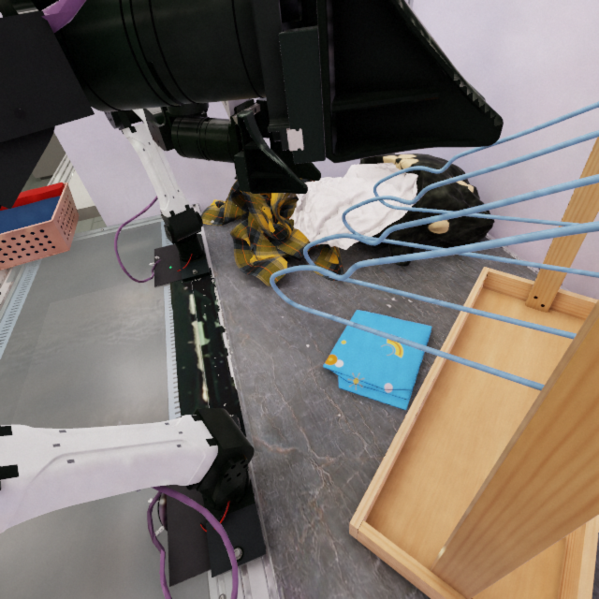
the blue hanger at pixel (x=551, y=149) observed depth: 0.20 metres.
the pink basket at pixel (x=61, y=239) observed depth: 0.94 metres.
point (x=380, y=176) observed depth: 0.89 metres.
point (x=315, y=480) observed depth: 0.49 metres.
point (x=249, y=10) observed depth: 0.13 metres.
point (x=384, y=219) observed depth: 0.78 metres.
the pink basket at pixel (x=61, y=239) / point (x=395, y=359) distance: 0.97 metres.
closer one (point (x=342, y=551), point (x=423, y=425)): Point (x=342, y=551).
